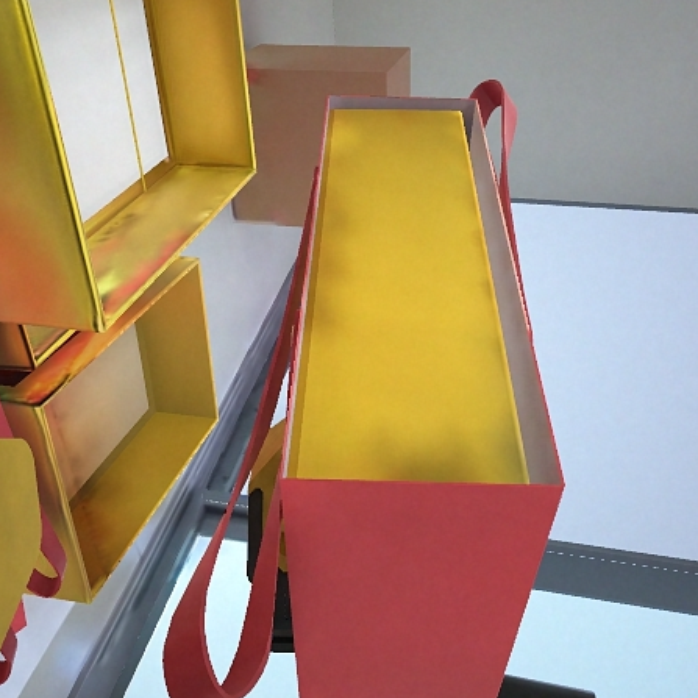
What depth would a depth sensor at the camera report for the red gift bag at pixel (398, 600)?
Answer: 17.2 cm
Between pixel (355, 628) and the red gift bag at pixel (398, 600), what's the distance?
Answer: 1.7 cm
At what distance from the camera does pixel (438, 195) appear?
Answer: 23.0 cm
How much distance separates the camera from pixel (355, 628)?
Answer: 18.1 cm
Say the depth of pixel (44, 398).
Answer: 33.4 cm
How far does pixel (392, 208) lie from the point of view of this shot?
Answer: 22.4 cm
Measure the straight-line distance from pixel (392, 208) to pixel (127, 408).
Answer: 32.9 cm
